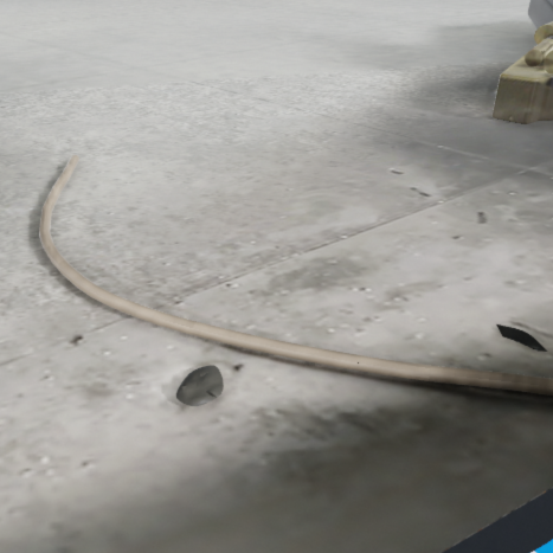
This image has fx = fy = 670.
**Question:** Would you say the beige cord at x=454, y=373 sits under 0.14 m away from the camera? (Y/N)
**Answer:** N

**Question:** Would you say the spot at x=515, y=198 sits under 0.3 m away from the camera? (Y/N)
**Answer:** N

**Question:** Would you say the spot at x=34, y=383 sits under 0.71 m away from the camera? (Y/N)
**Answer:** Y

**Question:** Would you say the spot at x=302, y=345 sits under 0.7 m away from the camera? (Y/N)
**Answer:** Y

